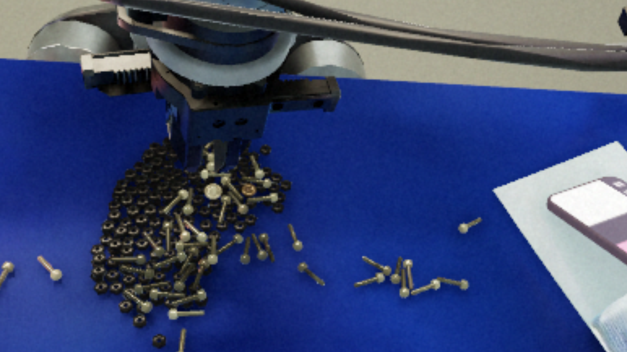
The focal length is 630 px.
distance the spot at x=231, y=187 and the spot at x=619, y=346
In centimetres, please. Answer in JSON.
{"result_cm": 26.2}
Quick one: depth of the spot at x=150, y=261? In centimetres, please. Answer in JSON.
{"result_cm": 38.8}
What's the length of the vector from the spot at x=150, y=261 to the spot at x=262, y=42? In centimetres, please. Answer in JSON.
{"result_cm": 19.3}
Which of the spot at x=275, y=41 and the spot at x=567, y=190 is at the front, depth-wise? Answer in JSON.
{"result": "spot at x=275, y=41"}
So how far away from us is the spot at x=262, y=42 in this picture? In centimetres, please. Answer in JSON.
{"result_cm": 24.8}
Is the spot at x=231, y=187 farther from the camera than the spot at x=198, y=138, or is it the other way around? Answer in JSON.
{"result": "spot at x=231, y=187"}
